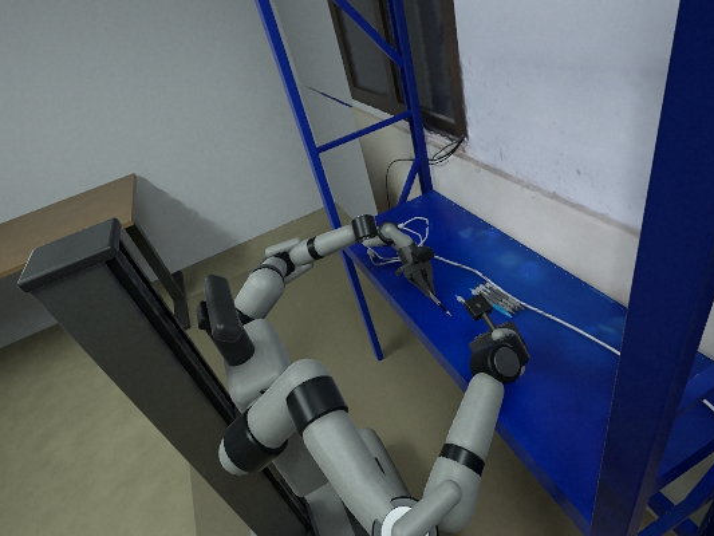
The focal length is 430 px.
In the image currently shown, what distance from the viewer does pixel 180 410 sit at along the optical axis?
779 millimetres

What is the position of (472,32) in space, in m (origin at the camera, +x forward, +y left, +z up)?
(1.054, -0.286, 0.582)

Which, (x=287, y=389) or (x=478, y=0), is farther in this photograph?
(x=478, y=0)

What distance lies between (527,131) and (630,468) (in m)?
0.786

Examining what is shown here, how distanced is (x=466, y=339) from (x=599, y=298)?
12.71 inches

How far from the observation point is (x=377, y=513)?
0.571m

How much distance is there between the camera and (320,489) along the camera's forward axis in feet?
4.324

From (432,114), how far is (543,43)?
0.555 metres

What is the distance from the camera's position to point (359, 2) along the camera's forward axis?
1.564m

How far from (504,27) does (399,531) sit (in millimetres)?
999

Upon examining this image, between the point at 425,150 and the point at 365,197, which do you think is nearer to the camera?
the point at 425,150

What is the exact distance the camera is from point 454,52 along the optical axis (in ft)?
3.788

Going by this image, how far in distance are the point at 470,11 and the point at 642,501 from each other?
1.040m

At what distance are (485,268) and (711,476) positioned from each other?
62.5 centimetres

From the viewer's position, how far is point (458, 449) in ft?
1.982

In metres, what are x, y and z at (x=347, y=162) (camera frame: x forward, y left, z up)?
(2.499, 0.054, 0.613)

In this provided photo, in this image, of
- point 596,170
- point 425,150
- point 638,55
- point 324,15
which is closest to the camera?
point 638,55

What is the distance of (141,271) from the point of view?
2.335 ft

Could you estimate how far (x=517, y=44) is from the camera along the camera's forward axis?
93.5 centimetres

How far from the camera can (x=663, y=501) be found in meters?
1.096

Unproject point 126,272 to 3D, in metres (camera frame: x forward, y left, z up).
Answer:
(0.637, 0.340, -0.007)

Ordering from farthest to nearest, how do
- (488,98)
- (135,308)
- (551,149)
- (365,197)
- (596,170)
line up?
(365,197), (488,98), (551,149), (596,170), (135,308)

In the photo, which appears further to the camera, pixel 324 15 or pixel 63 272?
pixel 324 15
